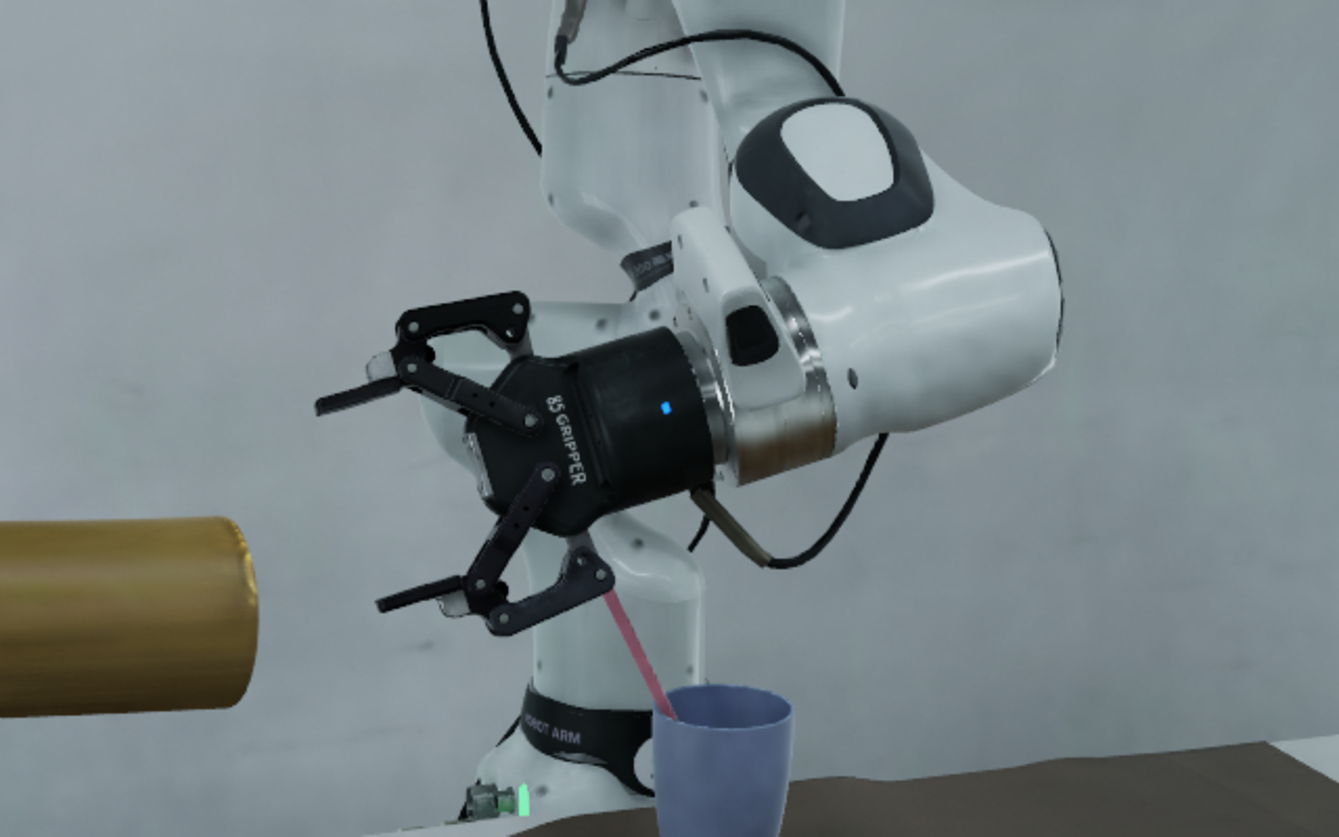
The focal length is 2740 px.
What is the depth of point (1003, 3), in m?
2.29
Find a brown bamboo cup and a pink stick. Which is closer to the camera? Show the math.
Brown bamboo cup: pixel (97, 647), depth ~ 108.6 cm
Pink stick: pixel (645, 664), depth ~ 148.0 cm
Compare the depths: 108.6 < 148.0
Answer: brown bamboo cup
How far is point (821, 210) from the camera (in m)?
1.25
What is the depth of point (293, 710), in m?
2.19
